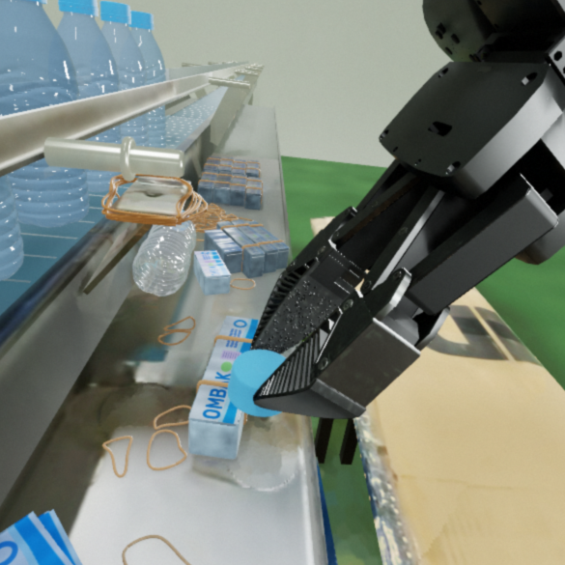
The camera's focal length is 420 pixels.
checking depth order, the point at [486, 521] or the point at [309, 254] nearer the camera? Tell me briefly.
That would be the point at [309, 254].
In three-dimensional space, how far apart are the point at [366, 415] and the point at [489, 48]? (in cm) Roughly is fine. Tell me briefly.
My estimate is 40 centimetres.
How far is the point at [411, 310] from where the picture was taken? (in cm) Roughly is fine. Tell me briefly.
I'd estimate 17 centimetres.
